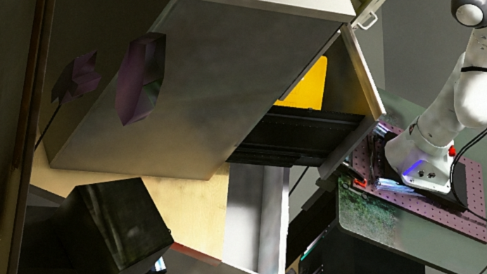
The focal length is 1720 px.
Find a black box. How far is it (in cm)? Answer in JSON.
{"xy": [134, 228], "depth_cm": 366.1}
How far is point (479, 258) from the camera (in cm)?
484.9
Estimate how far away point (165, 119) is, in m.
4.103
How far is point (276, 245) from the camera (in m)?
4.483
